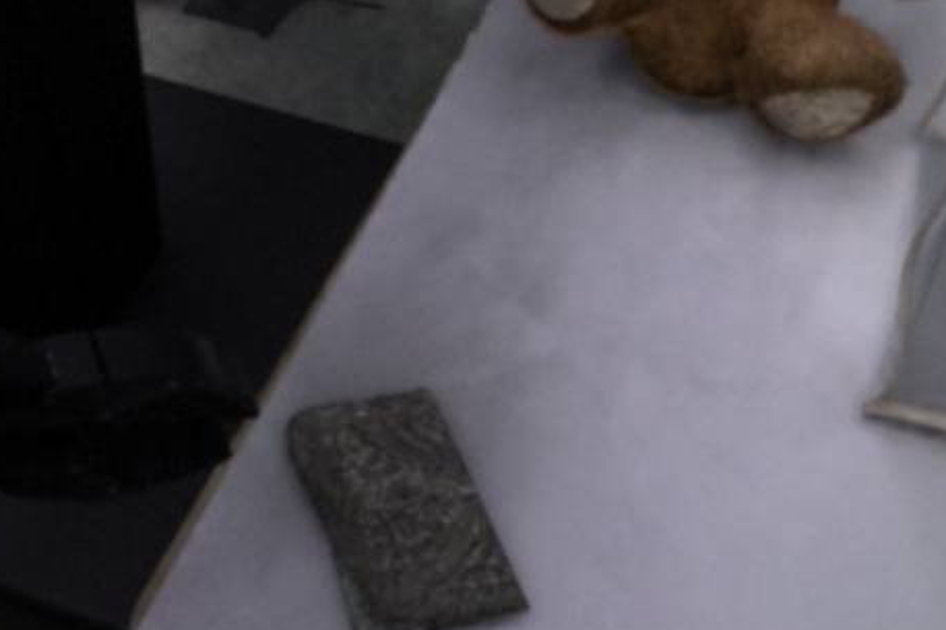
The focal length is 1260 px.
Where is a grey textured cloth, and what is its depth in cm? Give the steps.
Pixel: (379, 531)
Opposite edges: (330, 543), (474, 487)
Apparent size = √((474 − 330)² + (543 − 487)²) = 155 px
Real size ≈ 7.8 cm
Depth = focal length × real size / apparent size = 1260 × 7.8 / 155 = 63.4 cm
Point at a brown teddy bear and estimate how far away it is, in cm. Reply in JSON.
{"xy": [742, 5], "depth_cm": 76.9}
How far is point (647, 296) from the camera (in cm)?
71.5
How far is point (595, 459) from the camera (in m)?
0.642
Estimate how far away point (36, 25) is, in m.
0.818
